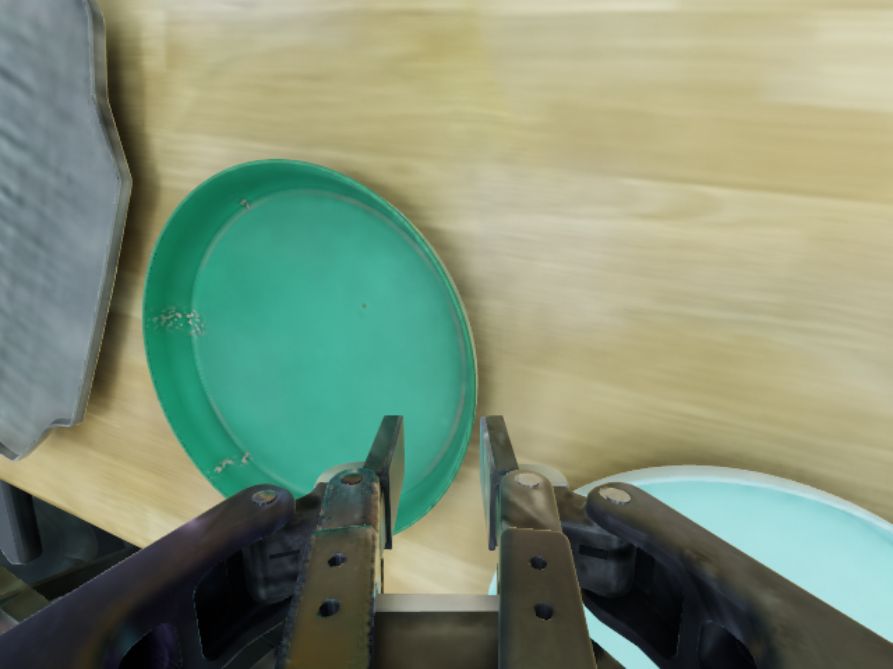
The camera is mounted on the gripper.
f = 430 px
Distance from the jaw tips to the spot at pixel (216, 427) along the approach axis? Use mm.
97
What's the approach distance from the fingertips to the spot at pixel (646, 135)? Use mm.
31
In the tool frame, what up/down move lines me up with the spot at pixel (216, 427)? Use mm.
39 down
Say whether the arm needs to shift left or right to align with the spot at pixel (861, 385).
right
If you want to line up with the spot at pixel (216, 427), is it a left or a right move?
left
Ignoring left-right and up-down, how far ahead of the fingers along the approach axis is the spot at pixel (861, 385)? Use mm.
7
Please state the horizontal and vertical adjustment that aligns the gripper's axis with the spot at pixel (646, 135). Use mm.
73 right, then 103 up
